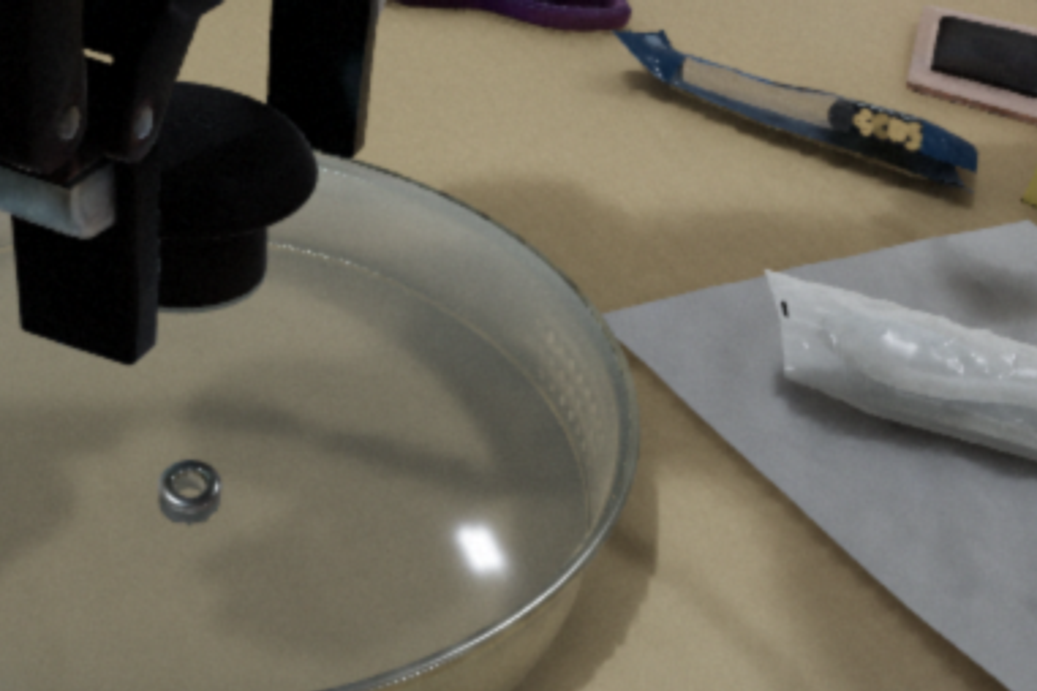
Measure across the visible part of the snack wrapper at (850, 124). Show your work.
True size ~ 14.4 cm
Edges: (628, 50), (976, 167)
Size in the image = sqrt((976 - 628)**2 + (167 - 50)**2) = 367 px
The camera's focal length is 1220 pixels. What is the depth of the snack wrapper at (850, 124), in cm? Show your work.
Depth = focal length * true size / size in the image = 1220 * 14.4 / 367 = 47.9 cm
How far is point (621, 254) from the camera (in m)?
0.398
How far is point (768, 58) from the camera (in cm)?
56.7
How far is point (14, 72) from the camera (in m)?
0.142
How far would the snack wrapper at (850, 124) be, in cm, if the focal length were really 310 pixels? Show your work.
Depth = focal length * true size / size in the image = 310 * 14.4 / 367 = 12.2 cm
